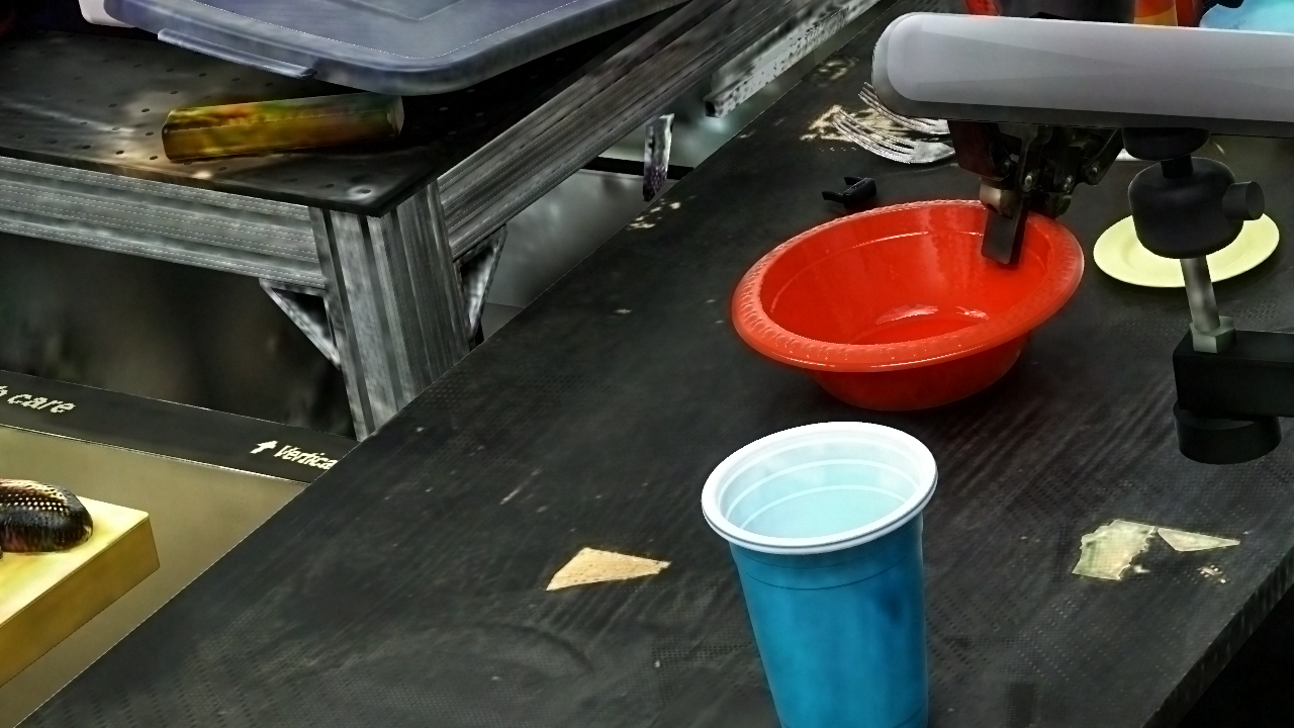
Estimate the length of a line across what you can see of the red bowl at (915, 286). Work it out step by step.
Real size ≈ 16.9 cm
Opposite edges: (742, 338), (1082, 273)
Size in pixels = √((1082 - 742)² + (338 - 273)²) = 346 px
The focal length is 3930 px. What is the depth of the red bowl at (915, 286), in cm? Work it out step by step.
Distance from the camera = focal length × real size / size in pixels = 3930 × 16.9 / 346 = 192.0 cm
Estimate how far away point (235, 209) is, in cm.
214.7
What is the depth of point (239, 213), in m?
2.145
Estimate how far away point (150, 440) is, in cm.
220.3
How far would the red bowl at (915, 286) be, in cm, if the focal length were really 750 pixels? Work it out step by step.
Distance from the camera = focal length × real size / size in pixels = 750 × 16.9 / 346 = 36.6 cm
